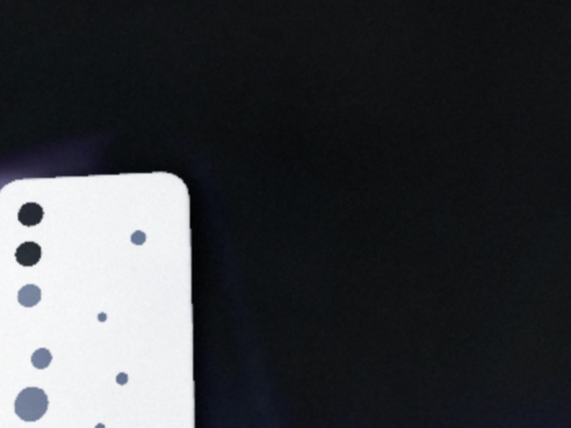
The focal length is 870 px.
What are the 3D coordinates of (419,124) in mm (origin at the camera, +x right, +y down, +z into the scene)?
(57, -39, 380)

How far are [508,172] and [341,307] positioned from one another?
9.2 cm

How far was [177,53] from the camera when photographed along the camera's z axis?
0.392 meters

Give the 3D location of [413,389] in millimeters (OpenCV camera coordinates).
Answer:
(48, 67, 339)

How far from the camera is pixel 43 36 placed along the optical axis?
39.5 cm

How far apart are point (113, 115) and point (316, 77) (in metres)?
0.092

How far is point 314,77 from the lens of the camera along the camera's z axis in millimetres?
388

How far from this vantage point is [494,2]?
1.323ft

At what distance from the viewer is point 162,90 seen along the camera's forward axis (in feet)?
1.262

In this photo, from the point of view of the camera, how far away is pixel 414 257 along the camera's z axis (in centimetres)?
35.8

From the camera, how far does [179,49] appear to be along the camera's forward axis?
1.288 feet

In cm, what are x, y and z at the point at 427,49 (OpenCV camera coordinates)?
(6.3, -7.4, 39.4)

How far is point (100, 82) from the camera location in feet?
1.266

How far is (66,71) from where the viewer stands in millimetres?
388

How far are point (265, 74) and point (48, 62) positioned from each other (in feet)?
0.328
